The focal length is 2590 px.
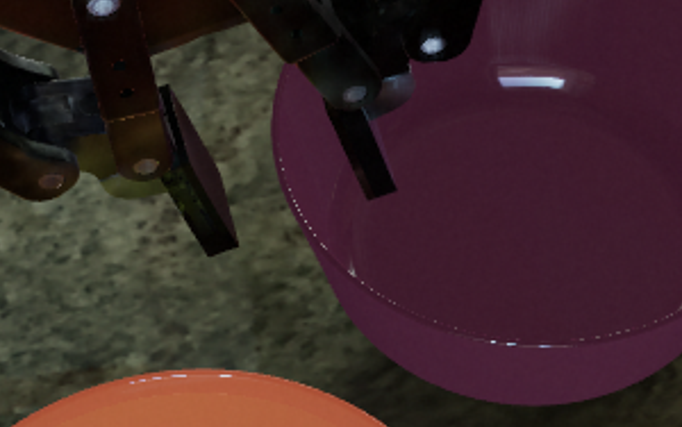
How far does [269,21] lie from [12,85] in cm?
6.7

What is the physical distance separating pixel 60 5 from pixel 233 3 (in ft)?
0.110

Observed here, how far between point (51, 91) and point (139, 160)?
23mm

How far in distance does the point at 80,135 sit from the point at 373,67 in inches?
2.38

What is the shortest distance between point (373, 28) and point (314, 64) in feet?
0.051

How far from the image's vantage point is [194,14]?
498 millimetres

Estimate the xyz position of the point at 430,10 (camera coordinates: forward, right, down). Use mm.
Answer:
(509, 18, -40)

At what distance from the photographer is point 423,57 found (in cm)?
52.1

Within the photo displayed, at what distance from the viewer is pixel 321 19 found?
498 millimetres

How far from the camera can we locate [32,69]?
1.748 feet

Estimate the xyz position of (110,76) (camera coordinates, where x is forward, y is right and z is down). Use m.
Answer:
(0.497, -0.044, -0.026)

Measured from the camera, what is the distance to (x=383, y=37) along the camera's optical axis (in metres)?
0.522

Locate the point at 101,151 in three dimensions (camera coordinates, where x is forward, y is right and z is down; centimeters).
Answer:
(53.1, -4.9, -1.3)

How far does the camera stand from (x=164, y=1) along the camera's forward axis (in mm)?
492

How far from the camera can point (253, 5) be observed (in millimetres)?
489

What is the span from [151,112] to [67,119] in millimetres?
28

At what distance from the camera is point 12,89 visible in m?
0.535

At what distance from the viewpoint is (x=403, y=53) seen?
0.528 meters
